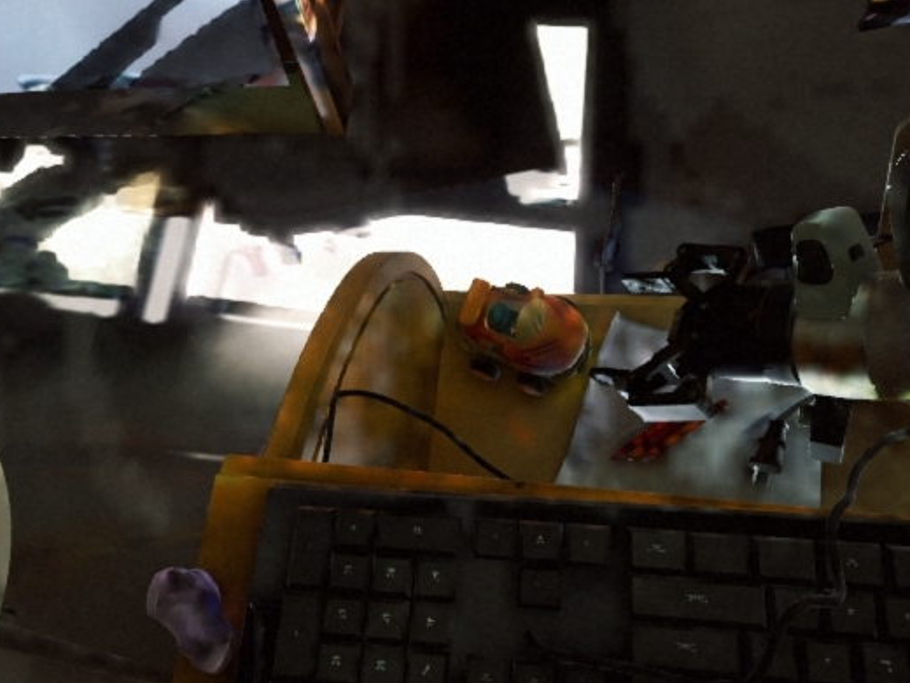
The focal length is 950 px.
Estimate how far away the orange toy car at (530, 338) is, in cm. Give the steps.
Actual size: about 12.7 cm
Endpoints: (458, 315), (589, 358)
Size in pixels = sqrt((589 - 458)^2 + (358 - 315)^2) = 138 px
Distance from the camera = focal length * actual size / size in pixels = 950 * 12.7 / 138 = 87.4 cm
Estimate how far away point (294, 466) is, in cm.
46.2
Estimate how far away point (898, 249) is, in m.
0.600
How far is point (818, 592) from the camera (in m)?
0.368
